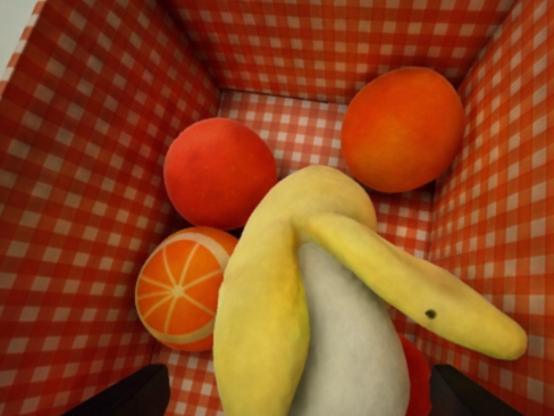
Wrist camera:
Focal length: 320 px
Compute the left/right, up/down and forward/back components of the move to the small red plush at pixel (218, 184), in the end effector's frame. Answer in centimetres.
Using the gripper's own axes, the move from the fingertips to the small red plush at pixel (218, 184) is 3.7 centimetres left, 4.3 centimetres up and 6.4 centimetres forward.
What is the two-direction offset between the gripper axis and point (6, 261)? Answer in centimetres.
The in-plane displacement from the gripper axis to point (6, 261) amounts to 9.8 centimetres left and 2.1 centimetres up.
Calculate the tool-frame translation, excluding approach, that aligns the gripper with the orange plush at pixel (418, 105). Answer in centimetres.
The sideways and vertical offset from the gripper's axis to the orange plush at pixel (418, 105) is 4.5 centimetres right and 7.5 centimetres up.
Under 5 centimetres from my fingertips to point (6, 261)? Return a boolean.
false
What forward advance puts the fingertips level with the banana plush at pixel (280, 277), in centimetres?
0.6 centimetres along the approach axis.
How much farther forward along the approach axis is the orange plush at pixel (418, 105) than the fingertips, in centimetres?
Still 6.6 centimetres.
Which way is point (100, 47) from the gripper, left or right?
For point (100, 47), it's left.
